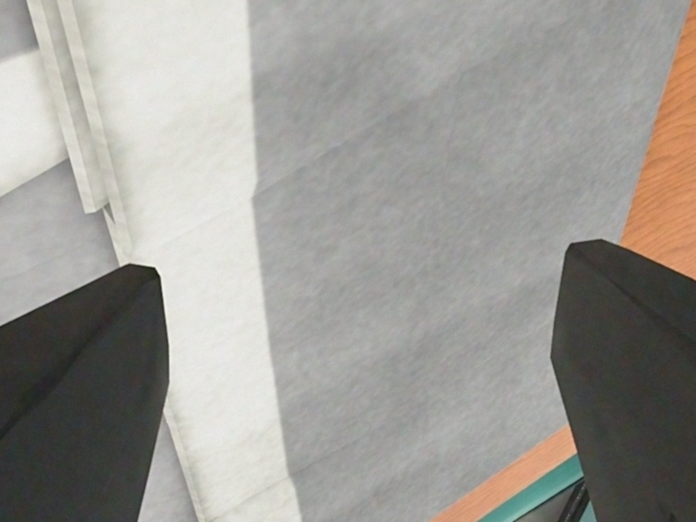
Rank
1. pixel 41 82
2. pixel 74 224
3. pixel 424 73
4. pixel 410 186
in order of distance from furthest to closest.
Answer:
pixel 410 186
pixel 424 73
pixel 74 224
pixel 41 82

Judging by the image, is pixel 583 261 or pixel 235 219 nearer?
pixel 583 261

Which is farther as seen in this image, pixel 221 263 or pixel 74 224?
pixel 221 263

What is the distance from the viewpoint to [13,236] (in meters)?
0.150

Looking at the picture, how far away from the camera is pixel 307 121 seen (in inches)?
6.38

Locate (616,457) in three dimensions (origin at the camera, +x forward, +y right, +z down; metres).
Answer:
(0.061, 0.019, 0.014)

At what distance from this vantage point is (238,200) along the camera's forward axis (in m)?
0.167

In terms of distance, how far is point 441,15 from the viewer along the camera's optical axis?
0.167 metres

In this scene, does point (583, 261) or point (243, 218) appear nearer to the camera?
point (583, 261)

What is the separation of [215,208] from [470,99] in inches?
2.62

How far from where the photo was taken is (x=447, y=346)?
261mm

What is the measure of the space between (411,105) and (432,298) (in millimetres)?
72

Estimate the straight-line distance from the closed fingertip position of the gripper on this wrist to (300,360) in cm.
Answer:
14.5

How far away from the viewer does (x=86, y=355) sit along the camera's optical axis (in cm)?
5.5

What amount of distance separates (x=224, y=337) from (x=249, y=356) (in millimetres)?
13

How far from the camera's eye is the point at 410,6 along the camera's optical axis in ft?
0.523

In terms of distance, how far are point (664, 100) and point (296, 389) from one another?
144 mm

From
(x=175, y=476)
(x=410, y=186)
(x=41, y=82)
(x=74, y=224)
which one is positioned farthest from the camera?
(x=175, y=476)

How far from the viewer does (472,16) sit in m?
0.174

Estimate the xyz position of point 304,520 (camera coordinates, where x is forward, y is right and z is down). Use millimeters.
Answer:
(264, -13, 79)

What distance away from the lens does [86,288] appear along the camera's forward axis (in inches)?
2.58

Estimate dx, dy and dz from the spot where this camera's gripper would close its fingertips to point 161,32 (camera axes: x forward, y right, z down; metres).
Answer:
(0.050, -0.028, -0.040)

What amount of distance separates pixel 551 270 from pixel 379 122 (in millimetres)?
113

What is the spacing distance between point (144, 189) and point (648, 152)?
19.1cm

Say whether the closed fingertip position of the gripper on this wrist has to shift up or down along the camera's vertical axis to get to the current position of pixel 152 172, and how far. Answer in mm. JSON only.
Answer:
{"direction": "up", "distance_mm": 21}

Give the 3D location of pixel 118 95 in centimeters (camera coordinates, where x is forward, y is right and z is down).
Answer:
(12.8, -3.4, -2.4)

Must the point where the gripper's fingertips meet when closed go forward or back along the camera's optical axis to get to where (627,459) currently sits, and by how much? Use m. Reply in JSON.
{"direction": "back", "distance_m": 0.016}
